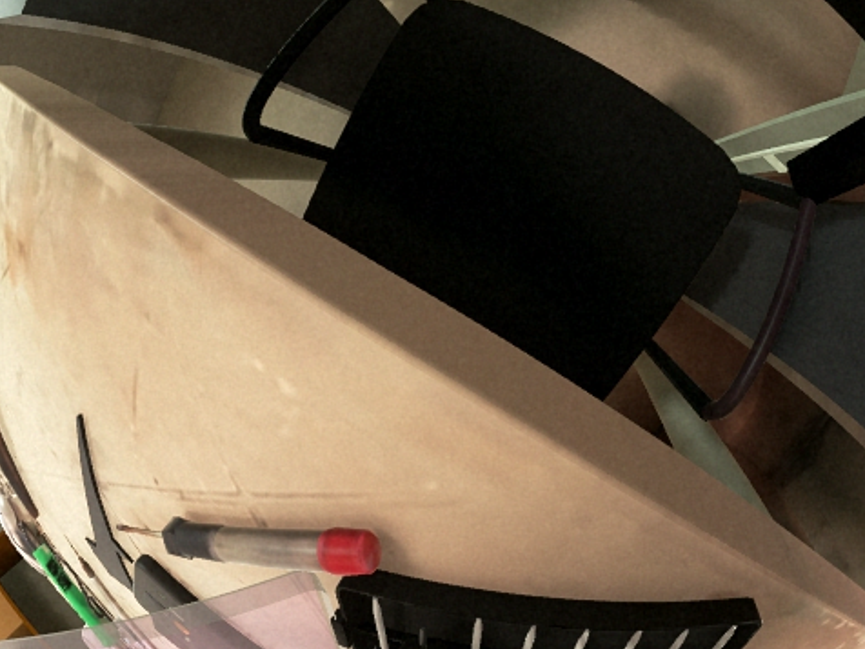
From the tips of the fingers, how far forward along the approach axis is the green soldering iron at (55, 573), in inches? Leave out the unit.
4.6

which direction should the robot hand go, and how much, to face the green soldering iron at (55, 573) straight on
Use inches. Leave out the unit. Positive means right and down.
-15.5, +6.8

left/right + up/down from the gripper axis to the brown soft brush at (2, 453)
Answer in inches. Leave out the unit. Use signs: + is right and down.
-13.8, +0.7

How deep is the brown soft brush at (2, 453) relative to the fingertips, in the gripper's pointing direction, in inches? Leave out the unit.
3.6

